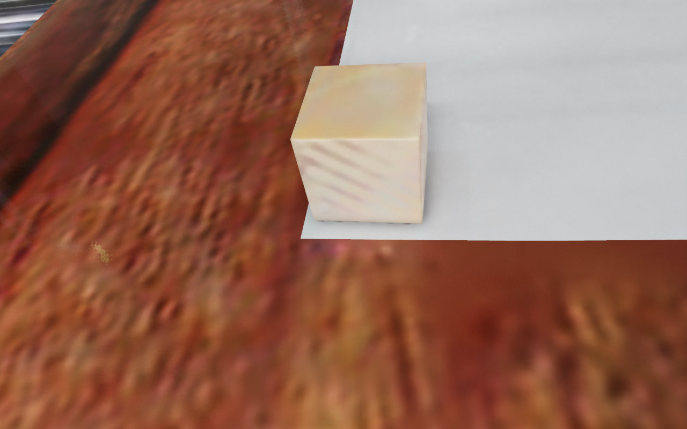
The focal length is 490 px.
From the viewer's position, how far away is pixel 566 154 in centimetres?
13.9

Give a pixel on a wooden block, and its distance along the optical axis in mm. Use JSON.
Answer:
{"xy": [379, 109], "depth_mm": 116}

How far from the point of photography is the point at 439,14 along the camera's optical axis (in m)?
0.199

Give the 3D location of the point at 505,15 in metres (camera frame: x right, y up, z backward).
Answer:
(0.063, 0.077, -0.191)

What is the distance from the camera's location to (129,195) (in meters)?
0.155

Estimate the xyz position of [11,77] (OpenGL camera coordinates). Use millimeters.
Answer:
(-146, 60, -216)

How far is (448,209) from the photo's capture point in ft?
0.434

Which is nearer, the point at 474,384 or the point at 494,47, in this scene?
the point at 474,384

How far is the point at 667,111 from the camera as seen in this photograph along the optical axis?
145 mm

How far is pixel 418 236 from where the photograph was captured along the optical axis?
128 mm

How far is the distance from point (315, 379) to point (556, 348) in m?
0.052

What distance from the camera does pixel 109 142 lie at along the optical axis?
0.174 m

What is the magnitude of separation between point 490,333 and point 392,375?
24 millimetres

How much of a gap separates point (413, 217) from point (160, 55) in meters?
0.144

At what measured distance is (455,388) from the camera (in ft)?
0.334

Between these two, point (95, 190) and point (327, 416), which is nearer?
point (327, 416)

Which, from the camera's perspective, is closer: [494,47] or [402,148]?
[402,148]

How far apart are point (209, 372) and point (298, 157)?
5.4cm
